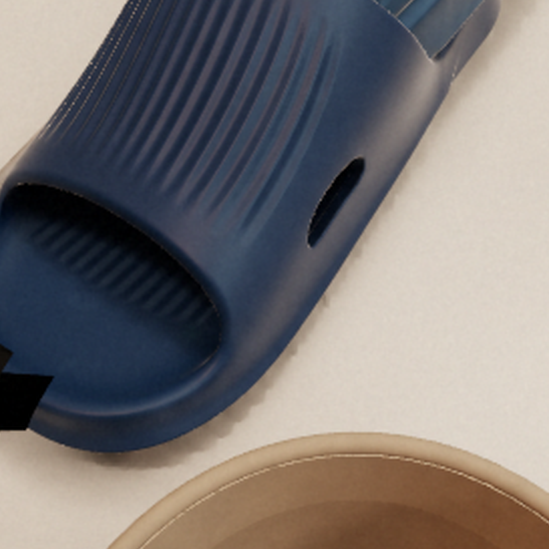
The camera depth at the surface at (397, 31) is 20.0 centimeters.
The camera depth at the surface at (324, 15) is 18.8 centimeters.
The camera depth at the blue slipper at (326, 89) is 18.9 centimeters.
The camera depth at the surface at (499, 57) is 29.2 centimeters.
The camera depth at the surface at (196, 240) is 17.8 centimeters.
